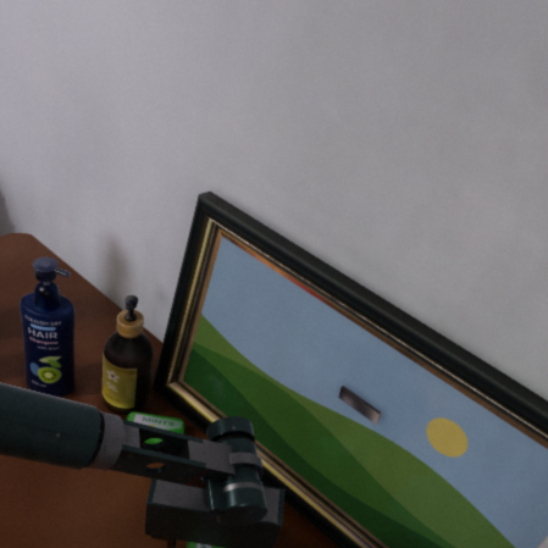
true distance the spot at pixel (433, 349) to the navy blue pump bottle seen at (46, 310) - 52.8 centimetres
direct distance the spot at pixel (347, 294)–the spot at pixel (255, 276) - 15.2 centimetres
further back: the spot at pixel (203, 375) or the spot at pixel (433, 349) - the spot at pixel (203, 375)
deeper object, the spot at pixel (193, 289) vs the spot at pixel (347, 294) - the spot at pixel (193, 289)
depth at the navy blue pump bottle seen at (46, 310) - 96.1 centimetres
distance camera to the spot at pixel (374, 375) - 85.5 centimetres
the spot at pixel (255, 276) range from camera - 93.0 centimetres
